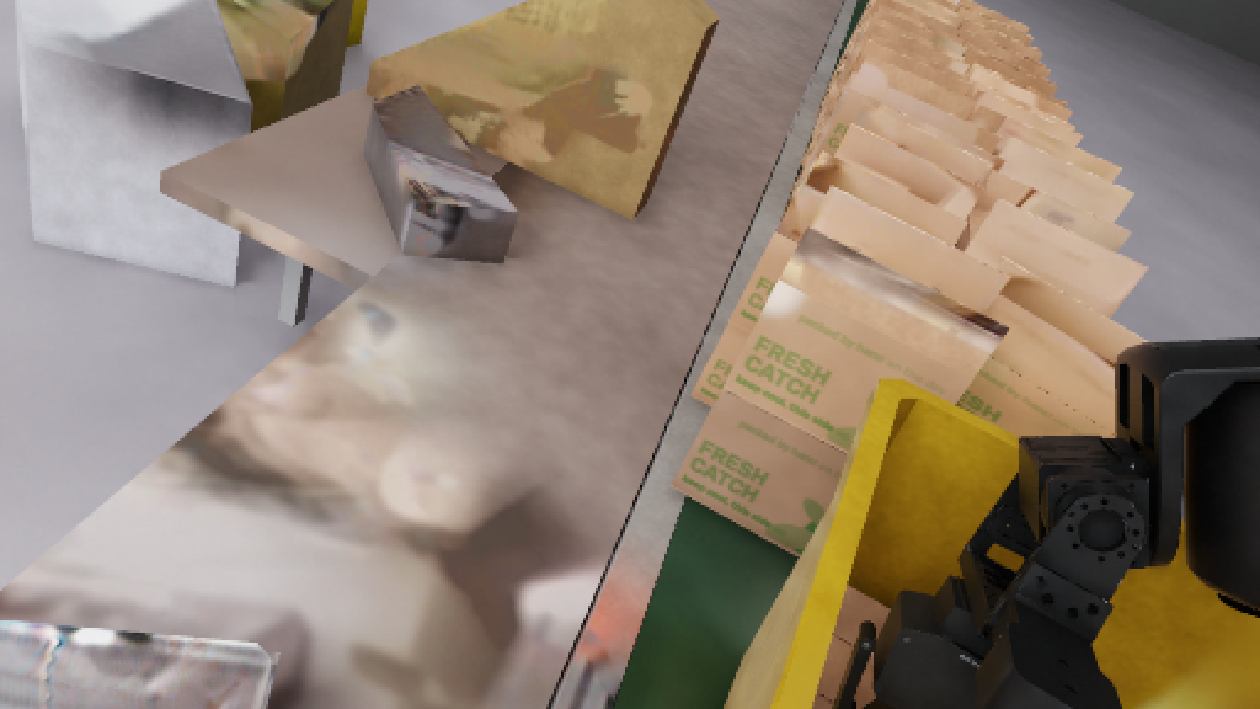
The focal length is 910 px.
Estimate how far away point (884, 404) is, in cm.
59.9
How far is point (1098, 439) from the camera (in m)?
0.477
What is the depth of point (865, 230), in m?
0.823
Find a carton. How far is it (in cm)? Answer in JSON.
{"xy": [746, 441], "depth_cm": 84.5}
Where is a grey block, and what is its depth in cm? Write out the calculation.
Pixel: (409, 139)
Edges: (389, 221), (473, 155)
Apparent span = sqrt((473 - 389)**2 + (221 - 155)**2) = 107 px
Real span ~ 14.8 cm
Distance = focal length * real span / apparent span = 910 * 14.8 / 107 = 125.9 cm
